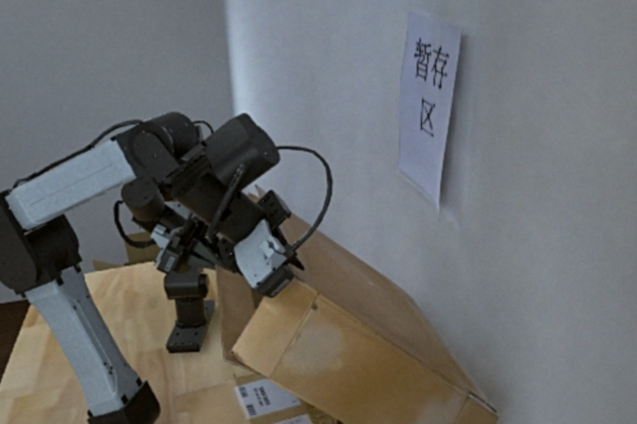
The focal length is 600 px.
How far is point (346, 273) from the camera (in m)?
0.963
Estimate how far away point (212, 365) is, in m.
1.175
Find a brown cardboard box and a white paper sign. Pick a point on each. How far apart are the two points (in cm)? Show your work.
Brown cardboard box: pixel (416, 384), depth ~ 81.0 cm
White paper sign: pixel (436, 40), depth ~ 96.8 cm
Offset across the image ~ 50.8 cm
Depth offset = 96.8 - 81.0 = 15.8 cm
Straight-line distance = sqrt(offset across the image**2 + depth offset**2) = sqrt(50.8**2 + 15.8**2) = 53.2 cm
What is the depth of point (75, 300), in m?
0.781
